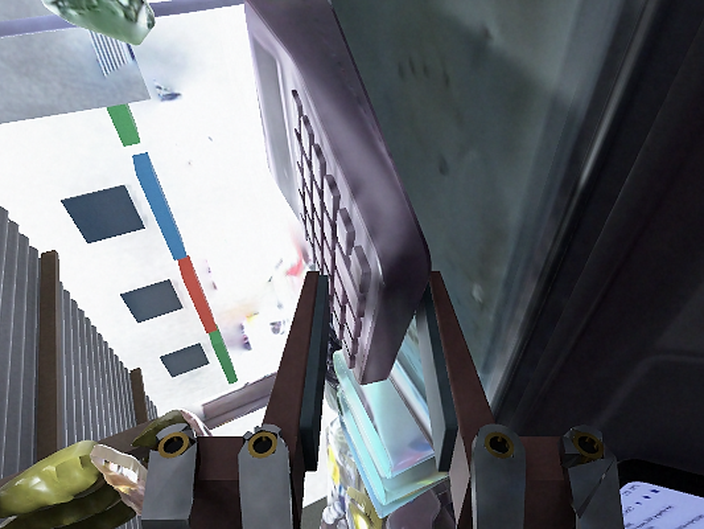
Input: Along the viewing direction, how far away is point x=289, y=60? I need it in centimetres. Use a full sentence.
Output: The depth of point x=289, y=60 is 16.6 cm.
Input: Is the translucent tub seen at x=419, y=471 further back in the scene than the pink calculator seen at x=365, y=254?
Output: Yep.
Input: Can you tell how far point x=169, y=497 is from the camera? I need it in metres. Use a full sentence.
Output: The depth of point x=169, y=497 is 0.084 m.
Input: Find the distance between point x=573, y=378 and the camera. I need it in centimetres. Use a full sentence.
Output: The distance between the lens and point x=573, y=378 is 15.6 cm.
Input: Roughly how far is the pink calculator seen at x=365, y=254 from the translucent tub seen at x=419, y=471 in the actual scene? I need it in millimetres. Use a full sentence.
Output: The distance separating the pink calculator seen at x=365, y=254 and the translucent tub seen at x=419, y=471 is roughly 496 mm.
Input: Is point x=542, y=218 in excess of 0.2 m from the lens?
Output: Nope.
